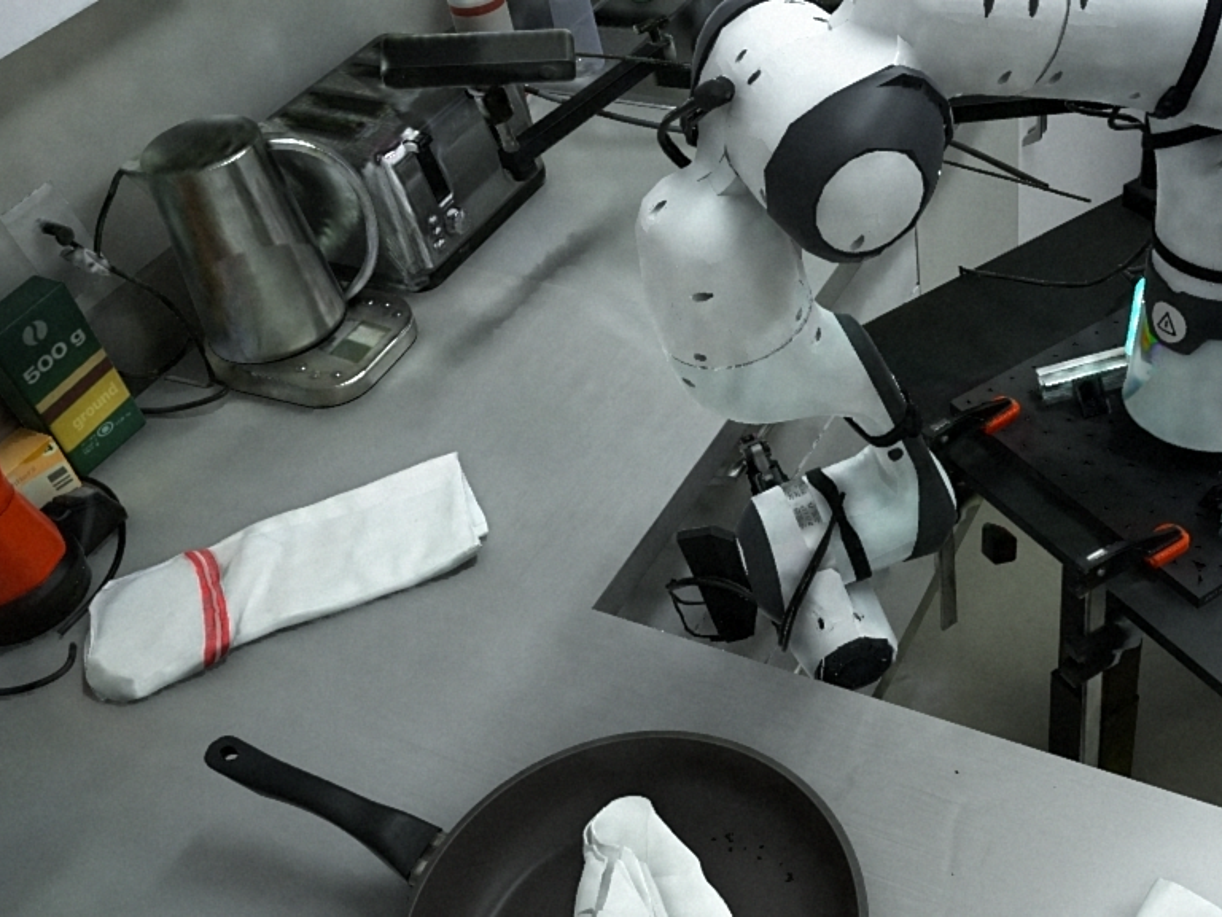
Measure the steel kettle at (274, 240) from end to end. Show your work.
True size ≈ 24.6 cm
Edge pixels: (210, 115), (324, 337)
Size in pixels = √((324 - 210)² + (337 - 115)²) = 250 px
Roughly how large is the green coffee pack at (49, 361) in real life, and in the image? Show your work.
True size ≈ 18.7 cm
Edge pixels: (3, 299), (115, 450)
Size in pixels = √((115 - 3)² + (450 - 299)²) = 188 px
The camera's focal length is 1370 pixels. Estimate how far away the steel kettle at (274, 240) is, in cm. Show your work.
Depth = focal length × true size / size in pixels = 1370 × 24.6 / 250 = 134.8 cm
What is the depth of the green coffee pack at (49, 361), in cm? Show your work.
Depth = focal length × true size / size in pixels = 1370 × 18.7 / 188 = 136.3 cm
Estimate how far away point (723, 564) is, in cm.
124.9
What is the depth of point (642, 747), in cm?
100.4
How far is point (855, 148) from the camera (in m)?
0.767
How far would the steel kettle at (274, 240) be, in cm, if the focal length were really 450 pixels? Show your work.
Depth = focal length × true size / size in pixels = 450 × 24.6 / 250 = 44.3 cm
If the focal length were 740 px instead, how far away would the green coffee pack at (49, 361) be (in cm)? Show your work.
Depth = focal length × true size / size in pixels = 740 × 18.7 / 188 = 73.6 cm
